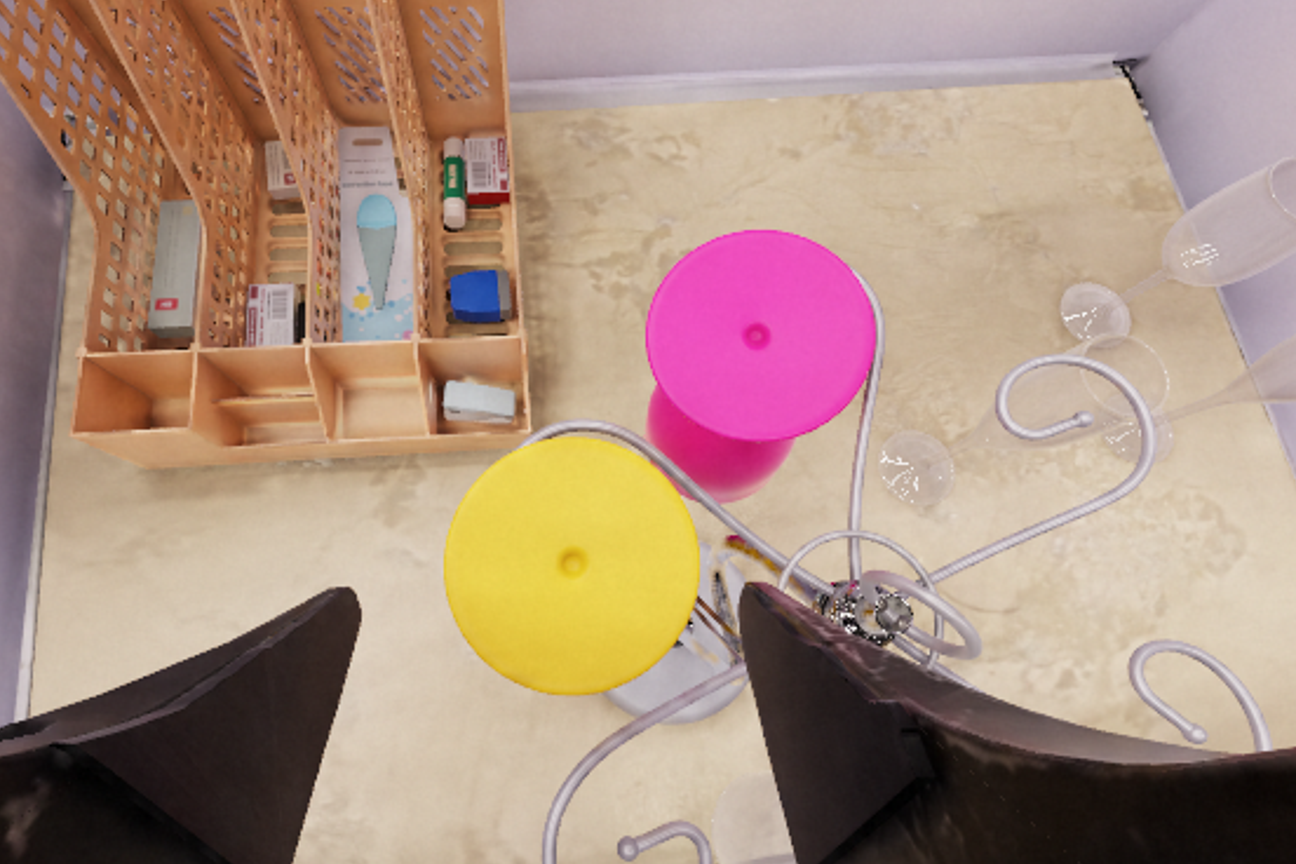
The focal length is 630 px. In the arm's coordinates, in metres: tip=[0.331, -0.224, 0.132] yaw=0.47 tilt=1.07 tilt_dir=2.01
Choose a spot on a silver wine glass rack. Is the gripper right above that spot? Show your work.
Silver wine glass rack: pixel (679, 686)
Spot straight below the gripper: (542, 589)
Error right in the picture ≈ 0.108 m
Error up in the picture ≈ -0.053 m
Picture right, in the arm's axes = (cos(yaw), sin(yaw)) = (cos(0.47), sin(0.47)) = (0.892, 0.453)
Picture up, in the arm's axes = (-sin(yaw), cos(yaw)) = (-0.453, 0.892)
Move = error right · picture right + error up · picture up = 0.108 · (0.892, 0.453) + (-0.053) · (-0.453, 0.892) = (0.120, 0.002) m
New position = tip + move = (0.331, -0.224) + (0.120, 0.002) = (0.451, -0.222) m
Distance to move = √(0.120² + 0.002²) = 0.120 m
Lined up (within 0.02 m)? 0.120 ≥ 0.02, so no
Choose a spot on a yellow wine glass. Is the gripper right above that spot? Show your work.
Yellow wine glass: pixel (541, 555)
Spot straight below the gripper: (542, 589)
Error right in the picture ≈ -0.001 m
Error up in the picture ≈ 0.009 m
Picture right, in the arm's axes = (cos(yaw), sin(yaw)) = (cos(0.47), sin(0.47)) = (0.892, 0.453)
Picture up, in the arm's axes = (-sin(yaw), cos(yaw)) = (-0.453, 0.892)
Move = error right · picture right + error up · picture up = -0.001 · (0.892, 0.453) + 0.009 · (-0.453, 0.892) = (-0.005, 0.008) m
New position = tip + move = (0.331, -0.224) + (-0.005, 0.008) = (0.326, -0.216) m
Distance to move = √((-0.005)² + 0.008²) = 0.009 m
Lined up (within 0.02 m)? 0.009 < 0.02, so yes
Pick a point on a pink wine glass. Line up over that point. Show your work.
Pink wine glass: pixel (766, 383)
Spot straight below the gripper: (542, 589)
Error right in the picture ≈ 0.075 m
Error up in the picture ≈ 0.068 m
Picture right, in the arm's axes = (cos(yaw), sin(yaw)) = (cos(0.47), sin(0.47)) = (0.892, 0.453)
Picture up, in the arm's axes = (-sin(yaw), cos(yaw)) = (-0.453, 0.892)
Move = error right · picture right + error up · picture up = 0.075 · (0.892, 0.453) + 0.068 · (-0.453, 0.892) = (0.036, 0.095) m
New position = tip + move = (0.331, -0.224) + (0.036, 0.095) = (0.367, -0.129) m
Distance to move = √(0.036² + 0.095²) = 0.102 m
Lined up to begin with (within 0.02 m)? 0.102 ≥ 0.02, so no
